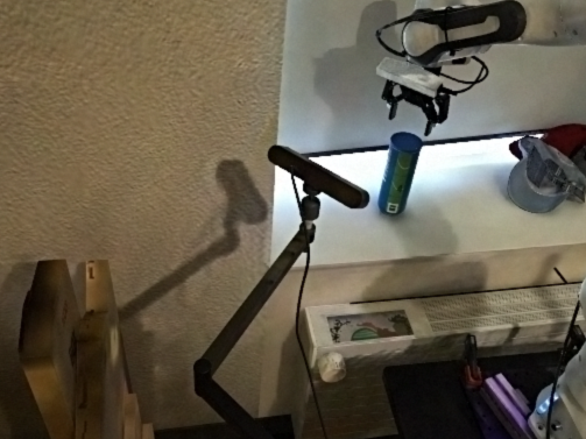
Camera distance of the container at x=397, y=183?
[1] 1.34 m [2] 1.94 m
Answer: [1]
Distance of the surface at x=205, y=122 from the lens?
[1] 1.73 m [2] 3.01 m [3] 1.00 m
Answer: [3]
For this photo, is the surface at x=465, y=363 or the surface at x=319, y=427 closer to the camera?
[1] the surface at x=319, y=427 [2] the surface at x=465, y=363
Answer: [2]
